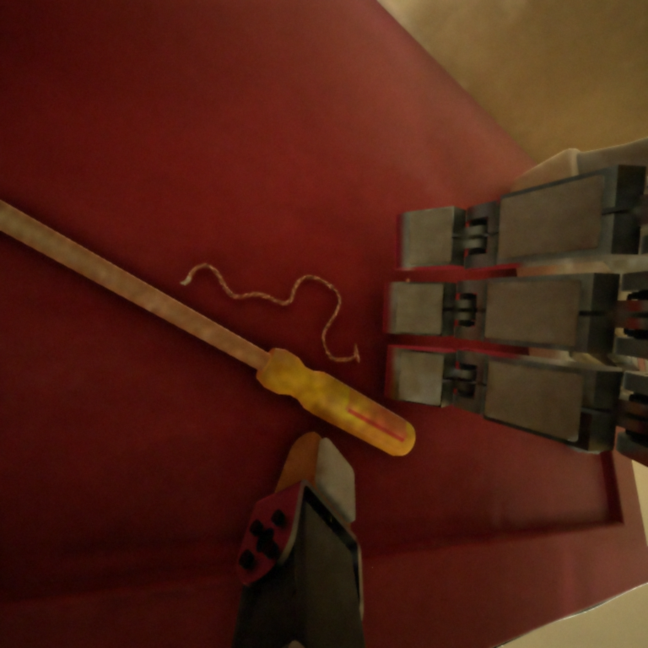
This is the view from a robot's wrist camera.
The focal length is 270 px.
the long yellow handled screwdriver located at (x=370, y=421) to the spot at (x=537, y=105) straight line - 407 millimeters
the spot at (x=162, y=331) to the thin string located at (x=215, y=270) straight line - 35 millimeters
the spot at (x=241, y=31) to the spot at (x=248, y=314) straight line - 175 millimeters
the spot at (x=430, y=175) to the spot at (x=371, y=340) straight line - 167 millimeters
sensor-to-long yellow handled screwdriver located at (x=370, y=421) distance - 131 millimeters
